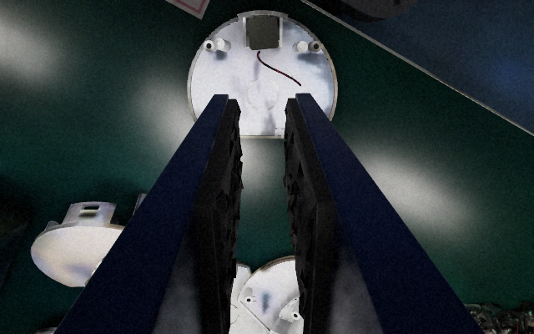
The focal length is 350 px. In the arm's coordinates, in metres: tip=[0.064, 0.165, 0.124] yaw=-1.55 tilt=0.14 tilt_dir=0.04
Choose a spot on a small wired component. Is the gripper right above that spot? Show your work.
Small wired component: pixel (267, 35)
Spot straight below the gripper: (262, 97)
Offset right in the image ≈ 0.003 m
Offset up in the image ≈ 0.032 m
Image right, in the arm's axes = (cos(yaw), sin(yaw)) = (cos(-1.55), sin(-1.55)) = (0.021, -1.000)
Image up, in the arm's axes = (-sin(yaw), cos(yaw)) = (1.000, 0.021)
Move = offset right * image right + offset up * image up = 0.003 * (0.021, -1.000) + 0.032 * (1.000, 0.021) = (0.032, -0.002) m
Goal = tip + move = (0.064, 0.165) + (0.032, -0.002) = (0.096, 0.163) m
Distance to move = sqrt(0.032^2 + (-0.002)^2) = 0.032 m
Lined up (within 0.02 m)? 0.032 >= 0.02, so no
